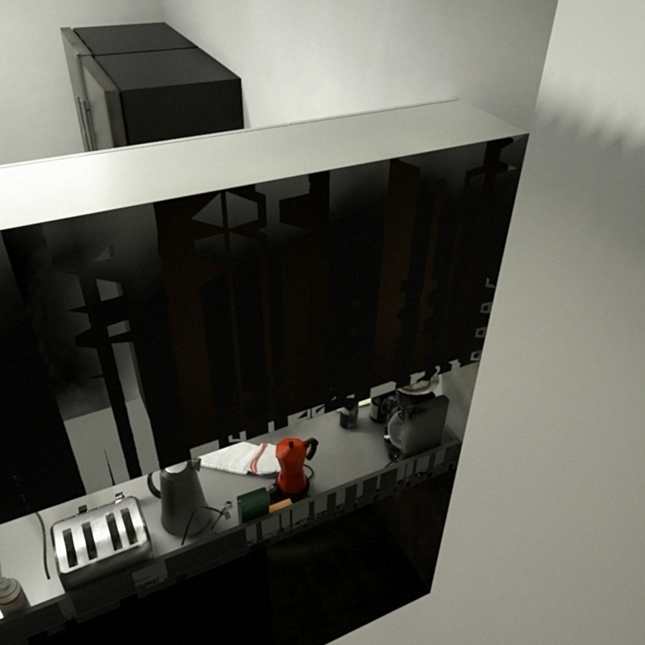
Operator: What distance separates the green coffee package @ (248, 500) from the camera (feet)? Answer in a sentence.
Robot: The green coffee package @ (248, 500) has a depth from the camera of 6.6 feet.
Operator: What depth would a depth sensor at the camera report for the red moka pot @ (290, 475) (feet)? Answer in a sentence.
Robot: As far as I can tell, the red moka pot @ (290, 475) is 7.1 feet from the camera.
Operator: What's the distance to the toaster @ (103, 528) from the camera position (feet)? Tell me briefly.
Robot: The camera is separated from the toaster @ (103, 528) by 6.3 feet.
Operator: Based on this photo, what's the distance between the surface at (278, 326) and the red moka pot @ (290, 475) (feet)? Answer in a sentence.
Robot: The distance separating the surface at (278, 326) and the red moka pot @ (290, 475) is roughly 2.5 feet.
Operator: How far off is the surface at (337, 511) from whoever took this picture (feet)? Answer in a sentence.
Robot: From the viewpoint of this photo, the surface at (337, 511) is 7.3 feet away.
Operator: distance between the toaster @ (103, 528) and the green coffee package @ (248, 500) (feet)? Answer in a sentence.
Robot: The segment joining the toaster @ (103, 528) and the green coffee package @ (248, 500) has a length of 1.5 feet.
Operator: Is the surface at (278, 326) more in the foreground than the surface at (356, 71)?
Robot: Yes
